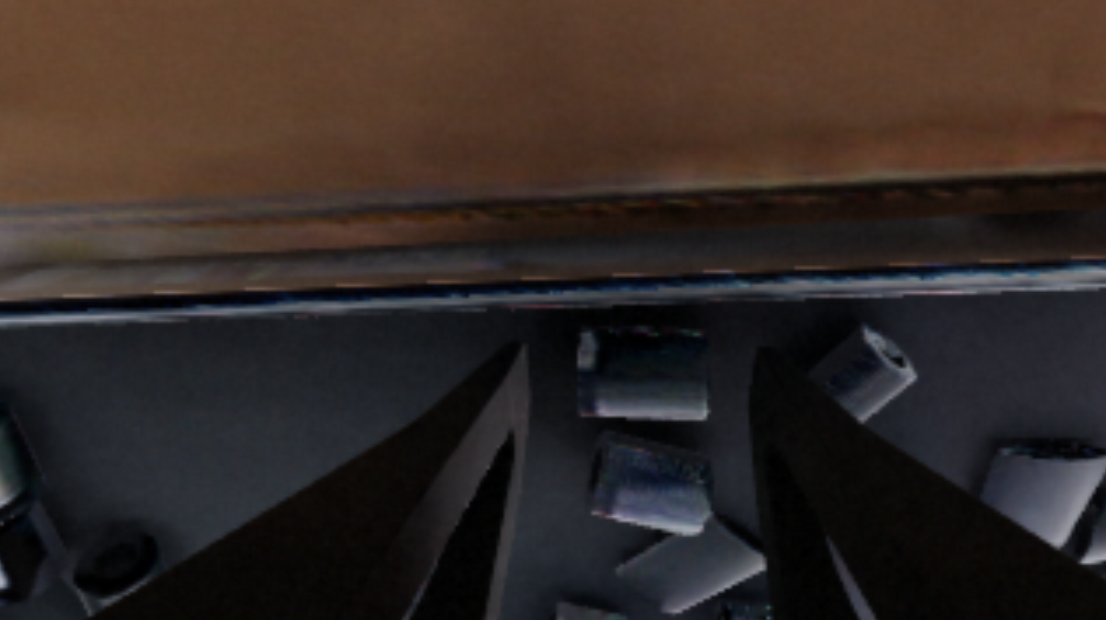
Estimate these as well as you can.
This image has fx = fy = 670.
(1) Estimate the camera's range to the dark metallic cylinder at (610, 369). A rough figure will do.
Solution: 11cm
